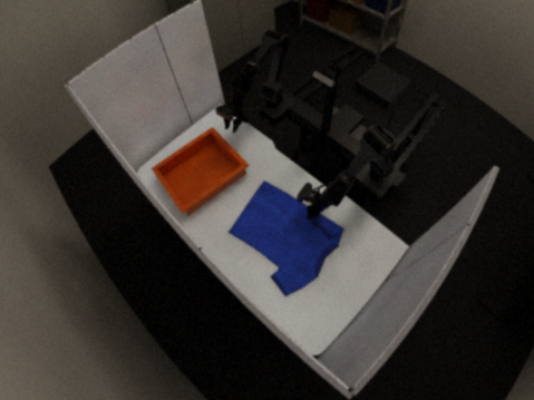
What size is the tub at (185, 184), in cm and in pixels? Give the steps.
Real size ≈ 35.0 cm
Edges: (168, 193), (232, 147)
Apparent size = √((232 - 168)² + (193 - 147)²) = 79 px
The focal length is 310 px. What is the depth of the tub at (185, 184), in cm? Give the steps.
Distance = focal length × real size / apparent size = 310 × 35.0 / 79 = 137.3 cm
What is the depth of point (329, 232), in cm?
120.0
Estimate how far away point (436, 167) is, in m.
2.10
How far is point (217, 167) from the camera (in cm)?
141.4
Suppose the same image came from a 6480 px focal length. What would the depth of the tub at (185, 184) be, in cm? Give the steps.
Distance = focal length × real size / apparent size = 6480 × 35.0 / 79 = 2870.9 cm
